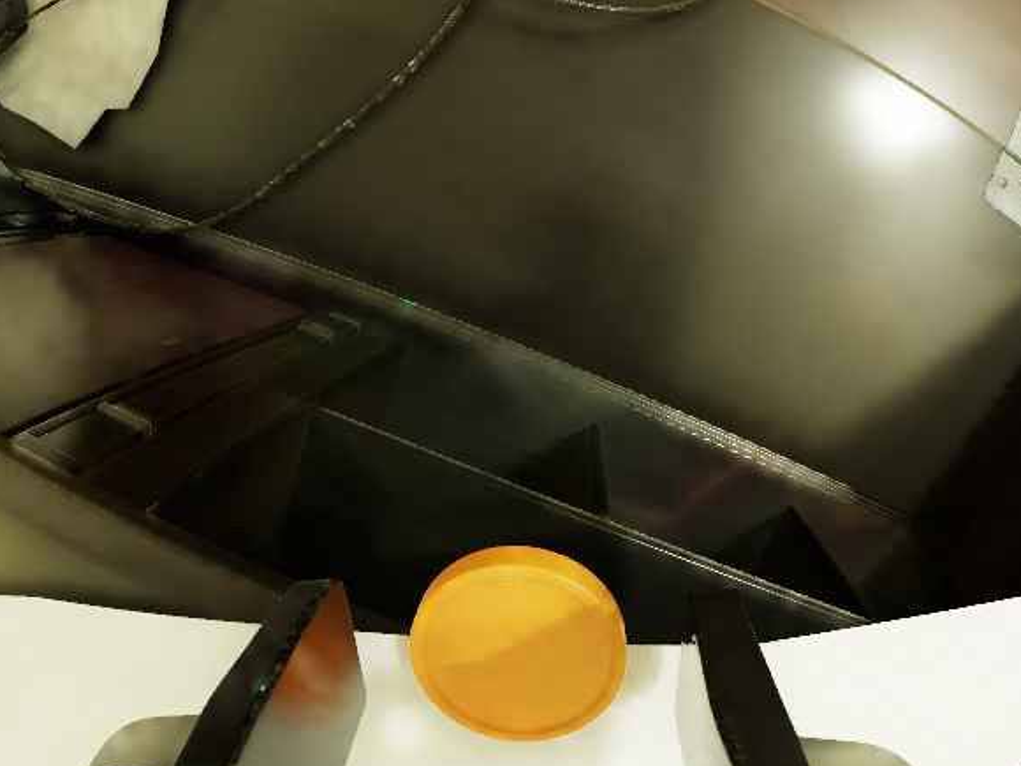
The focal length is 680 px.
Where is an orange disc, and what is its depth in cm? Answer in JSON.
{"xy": [483, 640], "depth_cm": 9.3}
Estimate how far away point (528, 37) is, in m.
0.287
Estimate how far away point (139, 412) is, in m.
0.157
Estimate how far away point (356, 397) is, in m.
0.268
